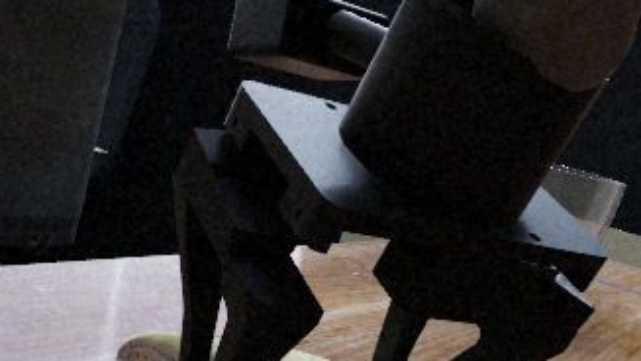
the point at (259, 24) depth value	12.6 in.
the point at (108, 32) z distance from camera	28.8 in.
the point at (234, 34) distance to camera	13.2 in.
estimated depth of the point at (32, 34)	26.3 in.
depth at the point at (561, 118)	9.4 in.
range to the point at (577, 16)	8.5 in.
